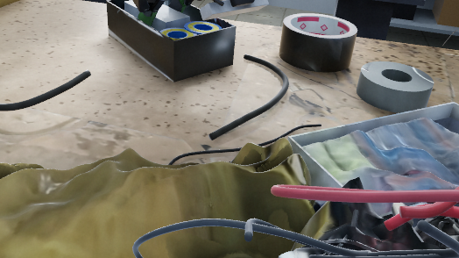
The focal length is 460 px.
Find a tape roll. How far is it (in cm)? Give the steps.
Position in the image: (311, 37)
Endpoints: (281, 36), (353, 48)
Size in pixels = √((353 - 281)² + (48 - 36)²) = 73 px
Actual size ≈ 9.6 cm
Depth = focal length × actual size / size in pixels = 460 × 9.6 / 73 = 60.5 cm
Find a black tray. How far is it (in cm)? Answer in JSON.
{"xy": [206, 60], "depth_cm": 58.7}
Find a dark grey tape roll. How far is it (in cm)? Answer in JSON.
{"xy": [390, 76], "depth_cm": 56.4}
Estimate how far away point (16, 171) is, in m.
0.341
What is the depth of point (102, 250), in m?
0.271
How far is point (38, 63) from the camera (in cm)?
60.3
